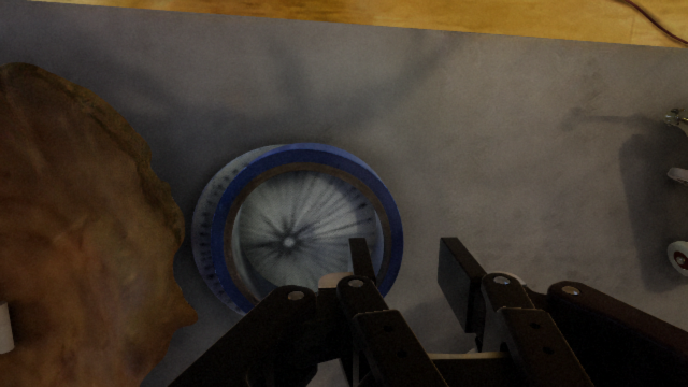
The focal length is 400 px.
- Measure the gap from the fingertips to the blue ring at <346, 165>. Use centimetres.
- Close to 4.8 cm.
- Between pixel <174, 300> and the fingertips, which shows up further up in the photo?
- The fingertips are further up in the photo.
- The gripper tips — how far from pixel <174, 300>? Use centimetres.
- About 10.6 cm from pixel <174, 300>.
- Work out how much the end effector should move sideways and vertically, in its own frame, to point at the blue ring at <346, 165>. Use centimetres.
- You'd move 2.2 cm left and 3.5 cm up.
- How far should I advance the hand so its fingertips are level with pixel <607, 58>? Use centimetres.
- 6.1 cm along the approach axis.
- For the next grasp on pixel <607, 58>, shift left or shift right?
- Pretty sure it's right.
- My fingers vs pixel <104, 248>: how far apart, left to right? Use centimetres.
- Should be 14.3 cm left.
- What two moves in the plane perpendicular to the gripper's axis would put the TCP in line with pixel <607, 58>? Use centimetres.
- Shift 11.7 cm right and 8.3 cm up.
